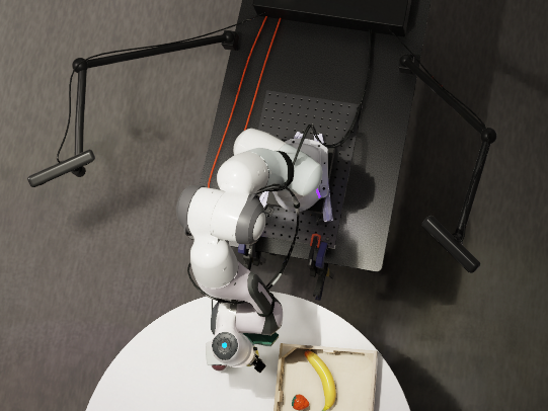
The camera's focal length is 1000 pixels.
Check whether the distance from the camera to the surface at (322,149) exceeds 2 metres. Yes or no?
Yes.
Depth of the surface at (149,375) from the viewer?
About 3.05 metres from the camera.
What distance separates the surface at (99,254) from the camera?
I'd estimate 3.95 metres.
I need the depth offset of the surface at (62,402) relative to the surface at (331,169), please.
Roughly 0.82 metres farther from the camera.
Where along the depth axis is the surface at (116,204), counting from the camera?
Roughly 3.98 metres from the viewpoint.
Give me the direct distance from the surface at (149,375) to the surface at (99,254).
That's roughly 1.00 metres.
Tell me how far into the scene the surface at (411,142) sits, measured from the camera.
That's 3.81 metres.
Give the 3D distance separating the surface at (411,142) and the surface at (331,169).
About 0.85 metres, straight-line.
